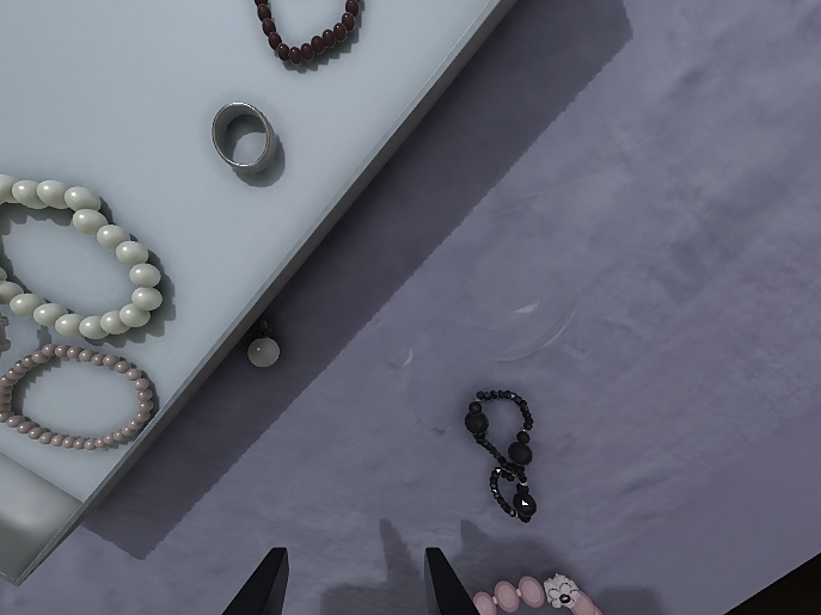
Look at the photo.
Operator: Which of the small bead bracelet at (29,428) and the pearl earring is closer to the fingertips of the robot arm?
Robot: I'd say the pearl earring.
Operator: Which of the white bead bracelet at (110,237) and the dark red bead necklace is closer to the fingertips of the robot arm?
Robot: I'd say the white bead bracelet.
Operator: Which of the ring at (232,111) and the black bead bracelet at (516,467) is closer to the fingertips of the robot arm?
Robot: I'd say the black bead bracelet.
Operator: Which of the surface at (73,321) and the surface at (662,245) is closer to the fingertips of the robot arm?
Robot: I'd say the surface at (73,321).
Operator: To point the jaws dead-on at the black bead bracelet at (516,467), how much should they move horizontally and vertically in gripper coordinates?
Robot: Move 7.5 cm right and 1.7 cm down.
